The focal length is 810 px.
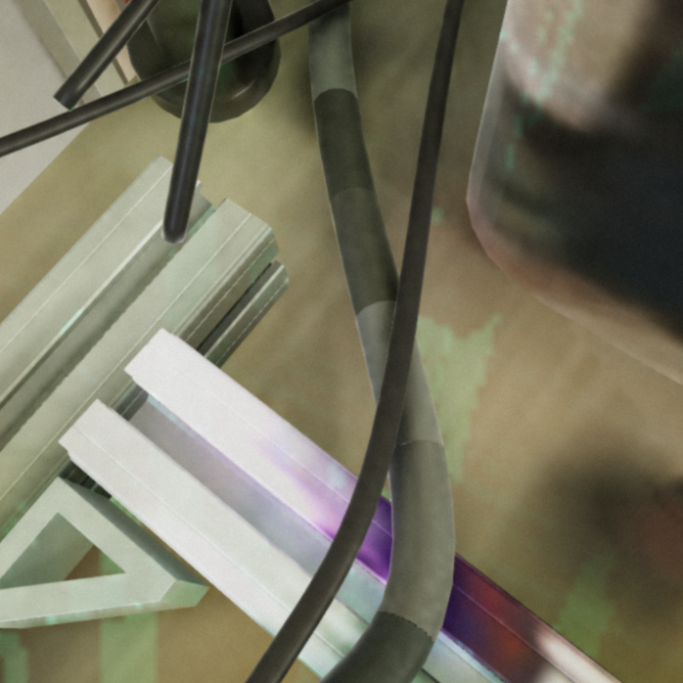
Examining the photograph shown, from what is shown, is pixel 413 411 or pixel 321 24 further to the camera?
pixel 321 24

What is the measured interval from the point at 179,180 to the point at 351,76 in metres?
0.093

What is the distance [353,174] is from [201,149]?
0.211ft

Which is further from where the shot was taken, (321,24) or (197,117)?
(321,24)

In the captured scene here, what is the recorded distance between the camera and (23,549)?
0.598ft

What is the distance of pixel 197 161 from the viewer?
155 mm

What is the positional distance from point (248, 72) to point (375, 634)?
17.4 cm

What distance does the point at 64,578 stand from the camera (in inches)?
8.31

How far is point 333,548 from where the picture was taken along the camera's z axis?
0.154 m

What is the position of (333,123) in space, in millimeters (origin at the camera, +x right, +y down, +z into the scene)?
(-2, -59, 219)

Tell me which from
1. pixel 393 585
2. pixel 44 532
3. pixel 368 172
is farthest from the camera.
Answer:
pixel 368 172

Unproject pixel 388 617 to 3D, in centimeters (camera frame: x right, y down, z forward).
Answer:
(0.9, 5.3, 15.4)

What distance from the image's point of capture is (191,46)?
9.56 inches

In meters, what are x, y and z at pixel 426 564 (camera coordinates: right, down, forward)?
(0.017, 0.044, 0.159)

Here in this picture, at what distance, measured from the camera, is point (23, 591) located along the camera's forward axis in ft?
0.587

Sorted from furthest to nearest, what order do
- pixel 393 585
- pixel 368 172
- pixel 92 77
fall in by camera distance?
pixel 368 172
pixel 393 585
pixel 92 77

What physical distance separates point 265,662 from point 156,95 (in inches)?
7.11

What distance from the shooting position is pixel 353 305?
195mm

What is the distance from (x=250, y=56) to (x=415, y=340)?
0.120m

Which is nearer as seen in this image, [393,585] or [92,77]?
[92,77]

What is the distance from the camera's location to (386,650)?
15.0 centimetres

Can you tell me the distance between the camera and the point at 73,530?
0.198 meters
